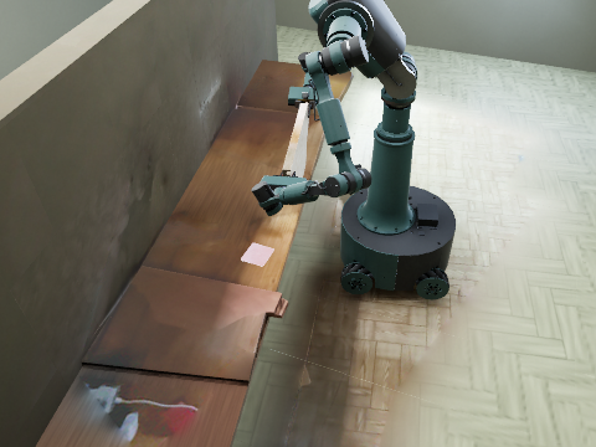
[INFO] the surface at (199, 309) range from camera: 5.5 ft
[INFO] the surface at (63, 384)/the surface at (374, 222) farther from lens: the surface at (374, 222)
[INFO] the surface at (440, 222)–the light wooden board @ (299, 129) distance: 2.3 ft
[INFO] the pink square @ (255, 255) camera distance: 6.2 ft
